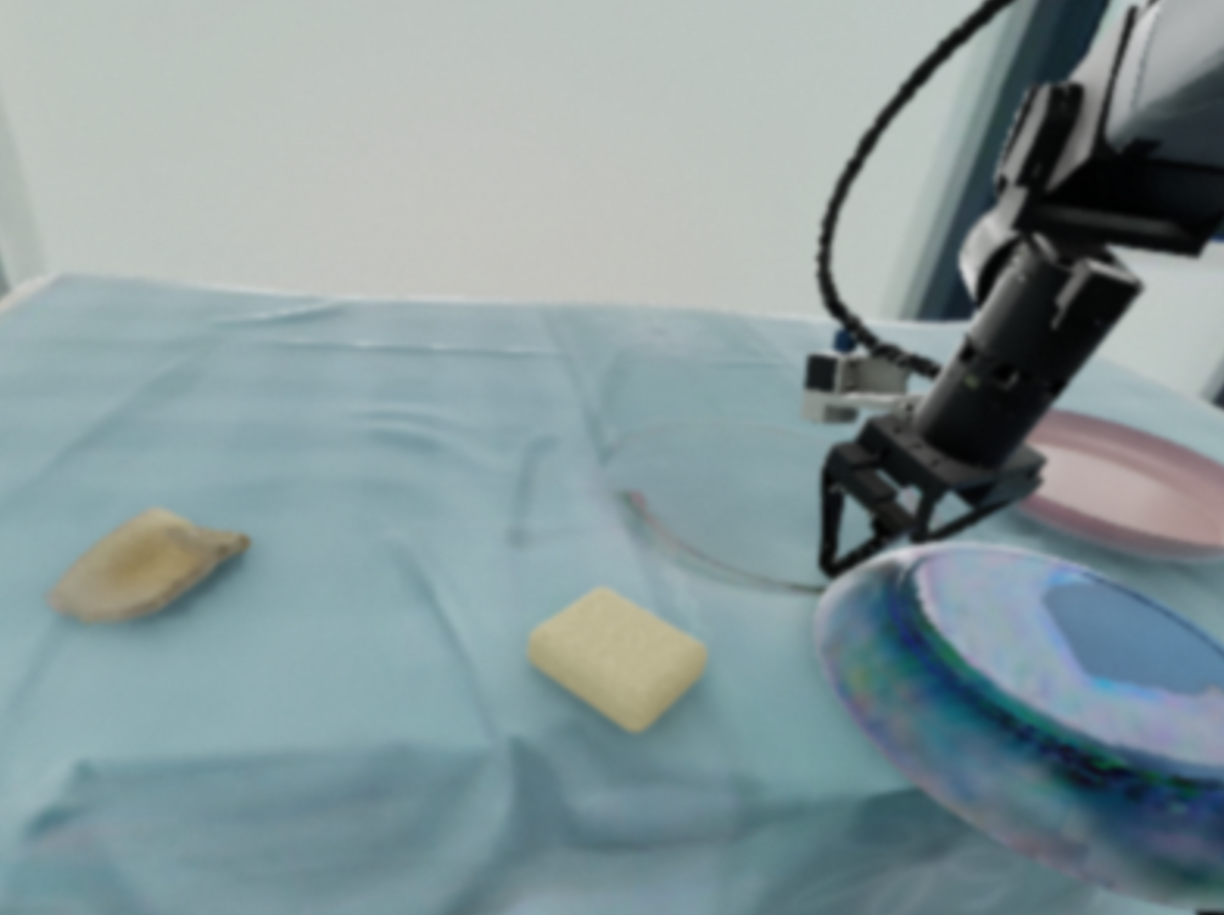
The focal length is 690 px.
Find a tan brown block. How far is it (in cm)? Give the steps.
Pixel: (110, 592)
Edges: (65, 619), (198, 526)
Apparent span = √((198 - 65)² + (619 - 526)²) = 162 px
Physical span ≈ 8.4 cm
Depth = focal length · physical span / apparent span = 690 · 8.4 / 162 = 35.8 cm
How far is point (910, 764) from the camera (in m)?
0.33
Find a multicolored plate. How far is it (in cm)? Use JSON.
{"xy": [1097, 676], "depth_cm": 35.2}
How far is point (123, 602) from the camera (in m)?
0.35
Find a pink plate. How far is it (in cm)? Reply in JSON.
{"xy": [1104, 471], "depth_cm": 64.2}
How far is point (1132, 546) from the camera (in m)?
0.50
